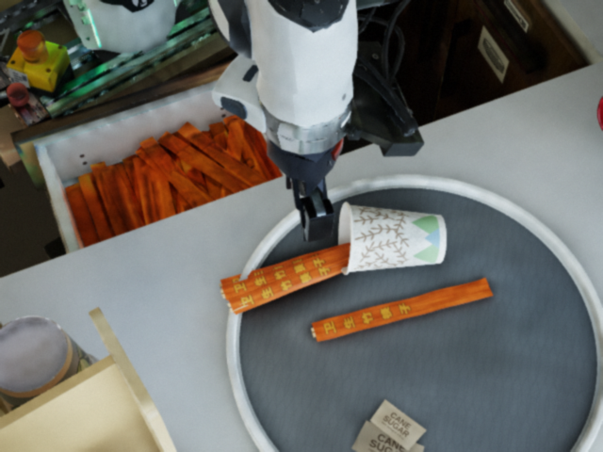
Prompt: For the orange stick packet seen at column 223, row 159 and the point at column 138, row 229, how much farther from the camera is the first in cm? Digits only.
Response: 19.8

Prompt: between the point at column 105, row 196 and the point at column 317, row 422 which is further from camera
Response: point at column 105, row 196

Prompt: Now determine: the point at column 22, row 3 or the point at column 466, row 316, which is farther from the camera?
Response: point at column 22, row 3

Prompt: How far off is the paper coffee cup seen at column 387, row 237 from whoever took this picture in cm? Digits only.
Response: 105.8

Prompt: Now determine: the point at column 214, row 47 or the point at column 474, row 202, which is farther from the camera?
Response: point at column 214, row 47

